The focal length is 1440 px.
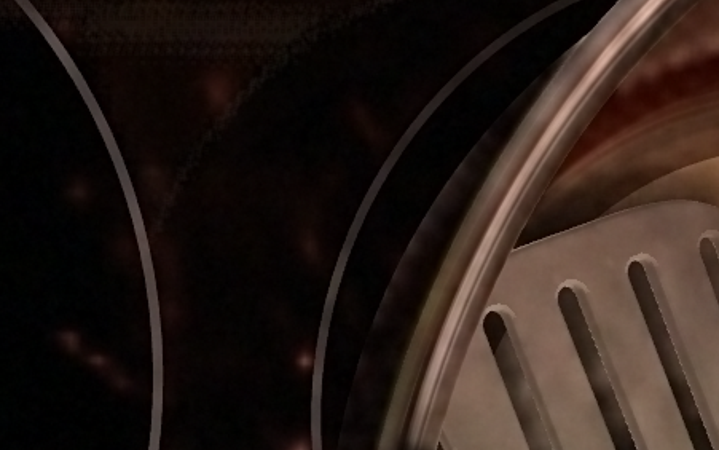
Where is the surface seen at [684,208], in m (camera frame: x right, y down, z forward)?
(0.030, -0.002, 0.136)

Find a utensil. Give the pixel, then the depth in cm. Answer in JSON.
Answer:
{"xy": [670, 233], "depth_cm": 13.5}

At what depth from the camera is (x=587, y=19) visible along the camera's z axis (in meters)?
0.145

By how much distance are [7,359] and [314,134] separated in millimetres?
35

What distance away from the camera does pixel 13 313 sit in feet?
0.429

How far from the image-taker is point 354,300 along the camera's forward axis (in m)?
0.140

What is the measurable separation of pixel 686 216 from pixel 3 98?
0.209ft

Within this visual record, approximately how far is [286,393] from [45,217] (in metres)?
0.028

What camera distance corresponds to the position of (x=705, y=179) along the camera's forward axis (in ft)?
0.464

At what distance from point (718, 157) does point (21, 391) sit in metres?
0.070

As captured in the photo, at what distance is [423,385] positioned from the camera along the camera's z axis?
0.083 m

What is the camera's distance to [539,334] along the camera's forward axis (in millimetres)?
130

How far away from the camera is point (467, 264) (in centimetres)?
8.4

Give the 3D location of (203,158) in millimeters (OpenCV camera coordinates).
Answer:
(-15, -6, 135)

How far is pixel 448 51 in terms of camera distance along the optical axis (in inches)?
5.56
